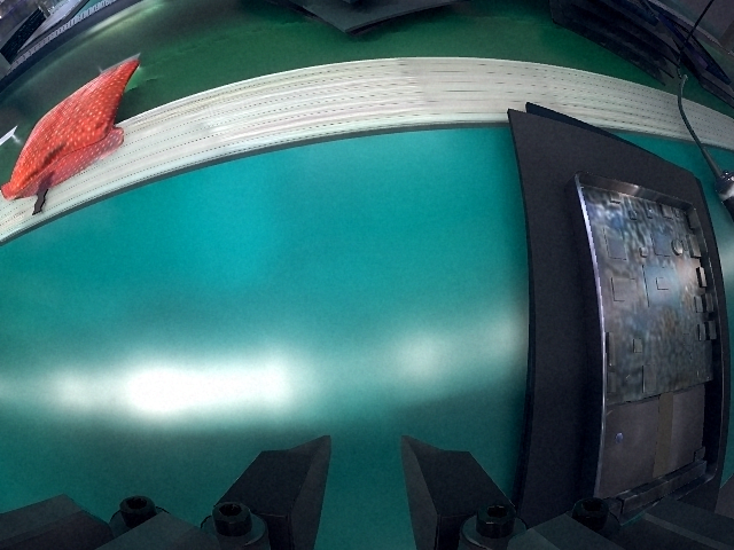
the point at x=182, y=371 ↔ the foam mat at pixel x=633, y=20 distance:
67.2 centimeters
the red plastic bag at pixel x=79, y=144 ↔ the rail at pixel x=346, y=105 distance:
25.3 centimeters
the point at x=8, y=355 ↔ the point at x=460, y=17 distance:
60.4 centimeters
